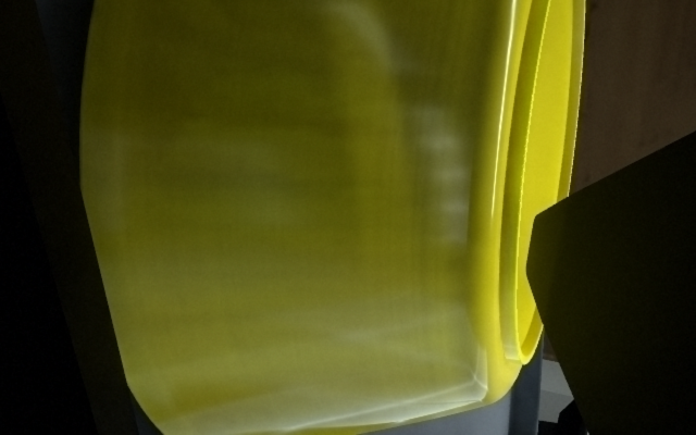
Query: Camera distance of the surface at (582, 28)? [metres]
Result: 0.204
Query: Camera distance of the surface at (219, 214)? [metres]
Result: 0.122
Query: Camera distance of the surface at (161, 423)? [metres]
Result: 0.147
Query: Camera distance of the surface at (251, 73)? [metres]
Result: 0.119
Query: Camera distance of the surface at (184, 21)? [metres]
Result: 0.119
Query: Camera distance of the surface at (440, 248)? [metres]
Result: 0.125
